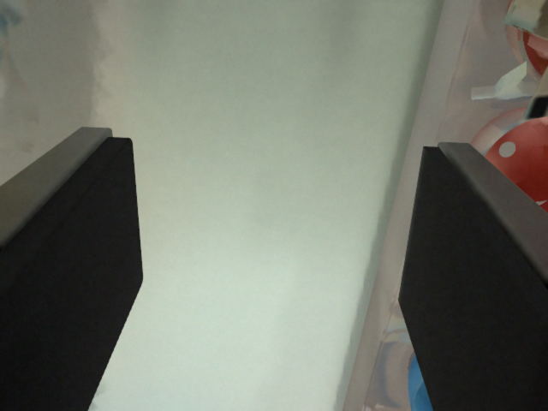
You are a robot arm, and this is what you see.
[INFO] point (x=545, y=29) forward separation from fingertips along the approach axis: 1.3 inches
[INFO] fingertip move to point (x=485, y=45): Right 1.7 inches; up 0.6 inches; forward 1.9 inches
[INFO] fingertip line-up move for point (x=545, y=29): Right 1.9 inches; up 0.8 inches
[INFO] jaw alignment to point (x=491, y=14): Right 1.7 inches; up 0.9 inches
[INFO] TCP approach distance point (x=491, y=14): 1.9 inches
